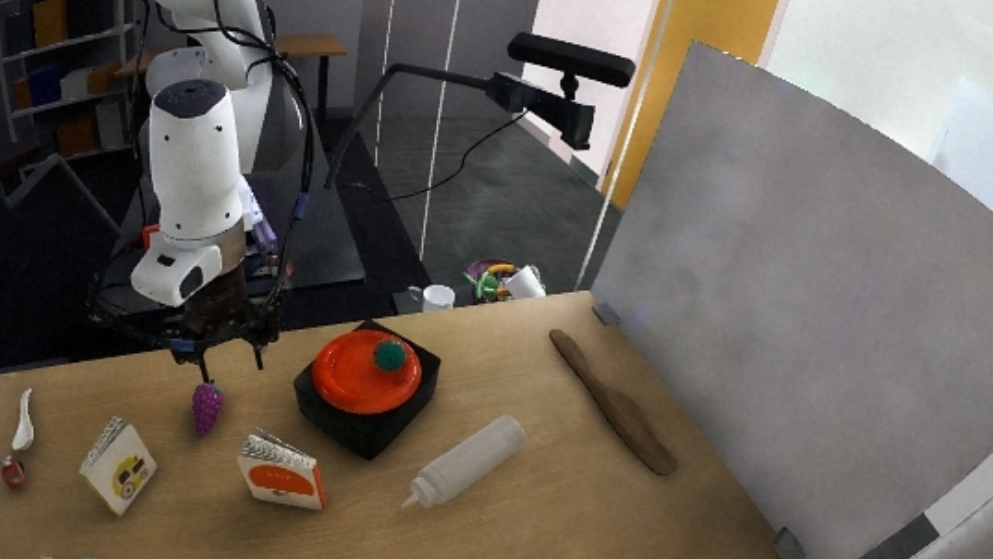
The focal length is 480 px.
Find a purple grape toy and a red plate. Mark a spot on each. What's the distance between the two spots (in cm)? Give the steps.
Purple grape toy: at (208, 402), depth ≈ 55.5 cm
Red plate: at (331, 376), depth ≈ 60.1 cm
Difference in the image plane ≈ 17.6 cm
Depth difference = 60.1 - 55.5 = 4.6 cm
Straight-line distance = √(difference in the image plane² + depth difference²) = √(17.6² + 4.6²) = 18.2 cm
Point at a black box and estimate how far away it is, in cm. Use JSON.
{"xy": [357, 430], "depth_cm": 55.3}
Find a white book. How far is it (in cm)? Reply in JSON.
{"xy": [115, 485], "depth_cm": 41.7}
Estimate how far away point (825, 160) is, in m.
0.52
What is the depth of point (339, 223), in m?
1.10
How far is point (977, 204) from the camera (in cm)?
34.7
